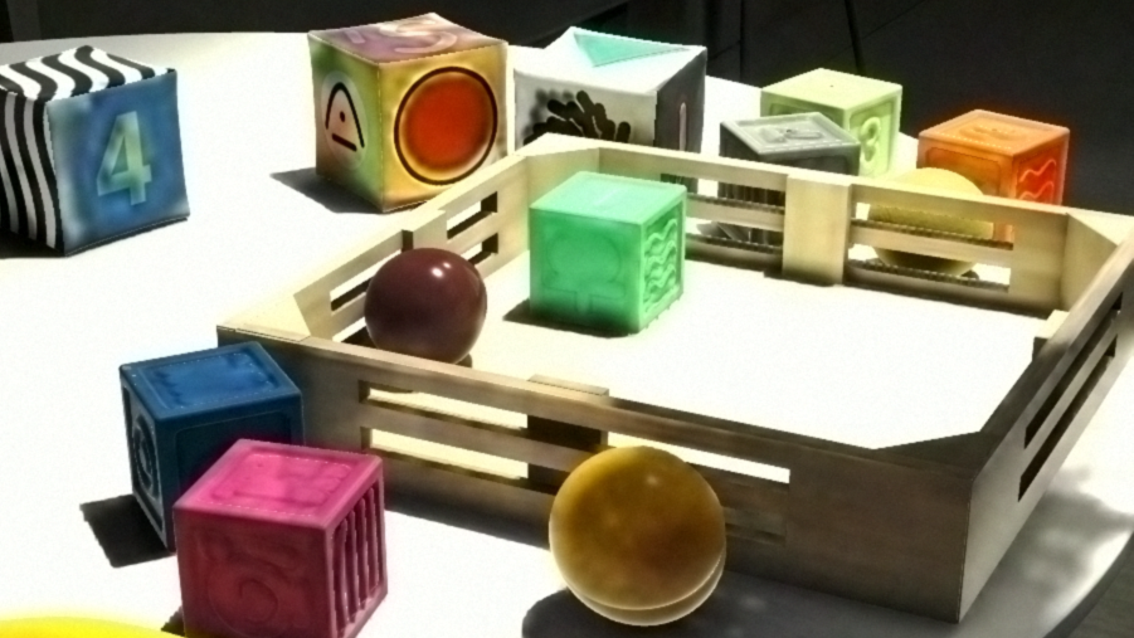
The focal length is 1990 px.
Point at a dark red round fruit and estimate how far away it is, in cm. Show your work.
Location: (417, 295)
Edges: (366, 290), (485, 314)
Size in the image = √((485 − 366)² + (314 − 290)²) = 121 px
Real size ≈ 5.0 cm
Distance from the camera = focal length × real size / size in the image = 1990 × 5.0 / 121 = 82.2 cm
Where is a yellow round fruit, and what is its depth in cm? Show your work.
Location: (608, 546)
Edges: (637, 445), (637, 625)
Size in the image = 625 − 445 = 180 px
Real size ≈ 5.8 cm
Distance from the camera = focal length × real size / size in the image = 1990 × 5.8 / 180 = 64.1 cm
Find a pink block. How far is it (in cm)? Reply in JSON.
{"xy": [282, 578], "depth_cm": 63.2}
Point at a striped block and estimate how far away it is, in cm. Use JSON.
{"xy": [106, 169], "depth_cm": 99.1}
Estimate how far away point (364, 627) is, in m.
0.668
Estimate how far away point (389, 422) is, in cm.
74.4
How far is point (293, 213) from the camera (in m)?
1.046
